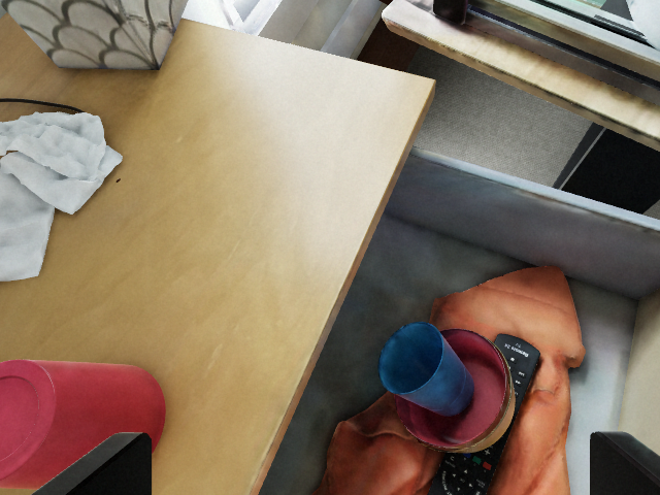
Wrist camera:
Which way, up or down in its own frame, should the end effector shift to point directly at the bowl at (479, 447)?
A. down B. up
A.
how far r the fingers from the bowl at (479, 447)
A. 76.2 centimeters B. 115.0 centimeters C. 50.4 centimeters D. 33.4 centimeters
D.
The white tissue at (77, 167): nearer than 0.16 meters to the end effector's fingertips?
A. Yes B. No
B.
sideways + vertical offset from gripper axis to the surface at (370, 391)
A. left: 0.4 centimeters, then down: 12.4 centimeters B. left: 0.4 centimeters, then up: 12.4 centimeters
A.
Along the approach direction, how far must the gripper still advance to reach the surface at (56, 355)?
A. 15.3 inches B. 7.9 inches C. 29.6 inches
B.
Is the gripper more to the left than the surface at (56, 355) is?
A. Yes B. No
B.
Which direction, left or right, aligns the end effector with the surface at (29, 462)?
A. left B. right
A.
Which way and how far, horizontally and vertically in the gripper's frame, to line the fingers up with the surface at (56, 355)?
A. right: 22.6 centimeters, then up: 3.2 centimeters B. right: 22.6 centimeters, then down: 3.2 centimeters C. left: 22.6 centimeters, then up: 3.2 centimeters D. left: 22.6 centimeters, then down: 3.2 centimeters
D.
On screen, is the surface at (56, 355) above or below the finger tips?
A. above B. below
A.
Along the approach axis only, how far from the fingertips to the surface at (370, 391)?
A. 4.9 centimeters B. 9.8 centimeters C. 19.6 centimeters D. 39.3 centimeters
D.
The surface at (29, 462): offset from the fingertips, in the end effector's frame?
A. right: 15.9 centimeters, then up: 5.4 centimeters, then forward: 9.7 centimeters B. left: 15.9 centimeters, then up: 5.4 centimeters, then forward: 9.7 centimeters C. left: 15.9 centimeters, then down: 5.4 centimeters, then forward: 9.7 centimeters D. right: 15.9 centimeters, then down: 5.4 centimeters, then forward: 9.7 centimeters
C.
